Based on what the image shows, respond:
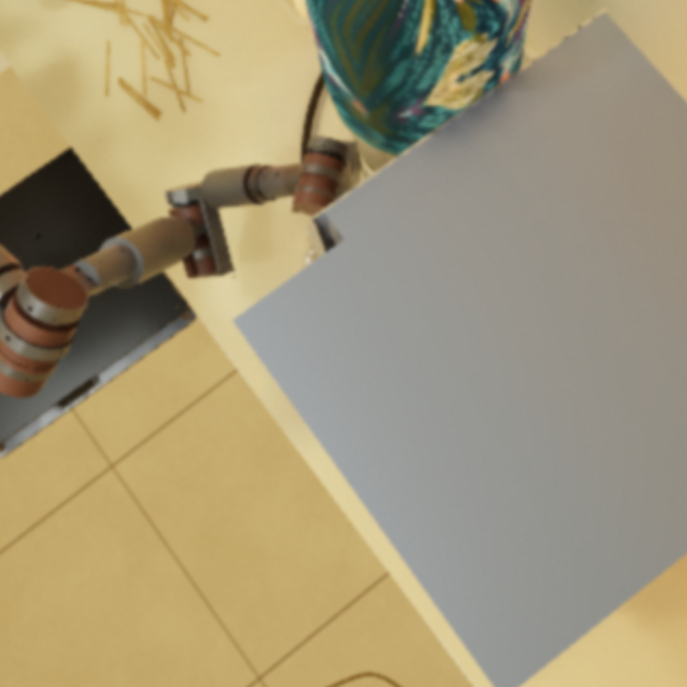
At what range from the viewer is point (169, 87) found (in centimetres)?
194.3

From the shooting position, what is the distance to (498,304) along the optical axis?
4.265 feet

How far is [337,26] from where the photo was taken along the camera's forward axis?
1.25 meters

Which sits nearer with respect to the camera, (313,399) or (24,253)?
(313,399)

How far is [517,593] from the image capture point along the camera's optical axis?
48.78 inches

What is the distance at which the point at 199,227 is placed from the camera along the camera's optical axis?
66.87 inches

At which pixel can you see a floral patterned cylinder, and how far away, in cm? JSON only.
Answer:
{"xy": [431, 31], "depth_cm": 121.9}

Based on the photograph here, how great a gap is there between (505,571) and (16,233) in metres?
1.58

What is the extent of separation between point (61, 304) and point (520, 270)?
1.850ft

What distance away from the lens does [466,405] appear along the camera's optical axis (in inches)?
50.45

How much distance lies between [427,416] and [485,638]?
0.806ft

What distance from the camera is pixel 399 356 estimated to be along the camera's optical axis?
51.13 inches

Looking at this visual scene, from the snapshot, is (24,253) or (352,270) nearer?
(352,270)

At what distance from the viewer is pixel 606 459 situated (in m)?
1.26

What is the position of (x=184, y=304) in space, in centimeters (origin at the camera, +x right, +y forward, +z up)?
(-33.9, 239.5, 8.3)

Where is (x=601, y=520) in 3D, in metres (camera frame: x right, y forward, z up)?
(0.285, 1.245, -0.194)

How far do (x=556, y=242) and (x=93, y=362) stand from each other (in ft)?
4.40
